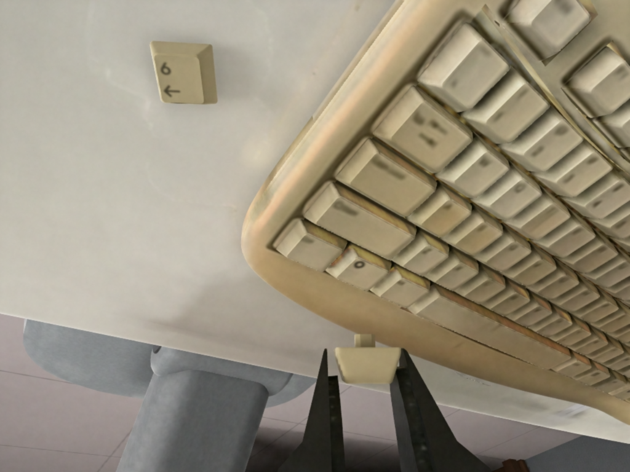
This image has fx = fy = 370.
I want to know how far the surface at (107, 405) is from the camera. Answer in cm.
131.1 cm
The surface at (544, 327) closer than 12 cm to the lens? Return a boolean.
false
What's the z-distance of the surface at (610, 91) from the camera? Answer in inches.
4.1 in
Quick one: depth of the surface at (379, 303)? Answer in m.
0.171 m
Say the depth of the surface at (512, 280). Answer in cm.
17.1 cm
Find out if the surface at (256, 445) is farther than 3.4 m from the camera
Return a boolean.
false
